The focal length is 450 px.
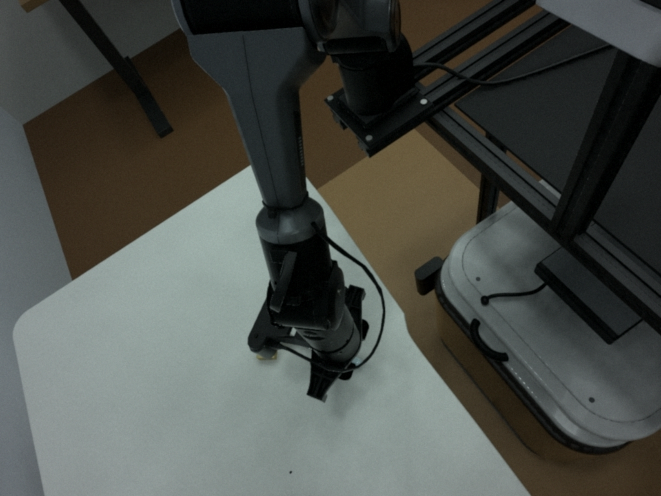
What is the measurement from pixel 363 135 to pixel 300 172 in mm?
323

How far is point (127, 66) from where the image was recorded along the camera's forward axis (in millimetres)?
2048

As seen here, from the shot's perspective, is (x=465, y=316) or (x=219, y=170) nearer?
(x=465, y=316)

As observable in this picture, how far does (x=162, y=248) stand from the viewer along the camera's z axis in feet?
2.738

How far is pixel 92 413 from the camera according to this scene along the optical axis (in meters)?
0.718

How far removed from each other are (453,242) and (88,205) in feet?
5.091

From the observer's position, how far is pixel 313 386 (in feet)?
1.754

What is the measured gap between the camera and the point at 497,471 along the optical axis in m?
0.559

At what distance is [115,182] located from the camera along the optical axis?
6.592 feet

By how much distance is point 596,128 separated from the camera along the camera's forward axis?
39.0cm

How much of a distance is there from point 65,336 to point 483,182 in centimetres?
85.6

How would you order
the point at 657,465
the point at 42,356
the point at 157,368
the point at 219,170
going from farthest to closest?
the point at 219,170 > the point at 657,465 > the point at 42,356 > the point at 157,368

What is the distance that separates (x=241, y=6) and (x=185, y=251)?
605 millimetres

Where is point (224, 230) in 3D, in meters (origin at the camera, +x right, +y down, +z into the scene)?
(-0.191, -0.031, 0.821)

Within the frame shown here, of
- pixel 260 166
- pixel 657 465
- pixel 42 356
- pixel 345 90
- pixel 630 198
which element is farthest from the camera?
pixel 657 465

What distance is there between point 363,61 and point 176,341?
516 mm

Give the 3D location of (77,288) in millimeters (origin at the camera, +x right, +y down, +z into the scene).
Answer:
(-468, 75, 838)

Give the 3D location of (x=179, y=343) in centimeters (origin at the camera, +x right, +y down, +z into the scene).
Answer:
(-24.5, 15.6, 73.8)

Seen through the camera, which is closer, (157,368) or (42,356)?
(157,368)

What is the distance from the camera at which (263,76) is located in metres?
0.288

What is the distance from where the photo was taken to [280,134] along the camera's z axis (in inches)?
12.20

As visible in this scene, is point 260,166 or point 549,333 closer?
point 260,166

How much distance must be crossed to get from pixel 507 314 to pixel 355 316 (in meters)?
0.504
